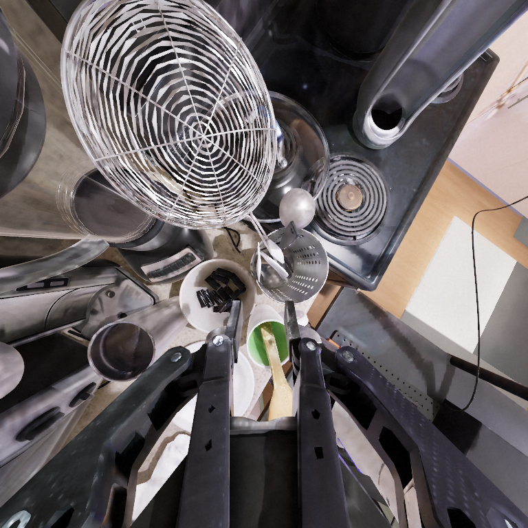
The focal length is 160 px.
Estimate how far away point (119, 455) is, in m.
0.06
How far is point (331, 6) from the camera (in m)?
0.35
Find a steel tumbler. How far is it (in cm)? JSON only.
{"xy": [124, 360], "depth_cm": 23.8}
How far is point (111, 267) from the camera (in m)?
0.35
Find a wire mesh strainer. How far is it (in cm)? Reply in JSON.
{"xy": [67, 71], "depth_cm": 9.6}
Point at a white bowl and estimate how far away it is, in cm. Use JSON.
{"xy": [211, 319], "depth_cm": 36.6}
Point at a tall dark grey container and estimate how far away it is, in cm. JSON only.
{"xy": [475, 25], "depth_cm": 25.5}
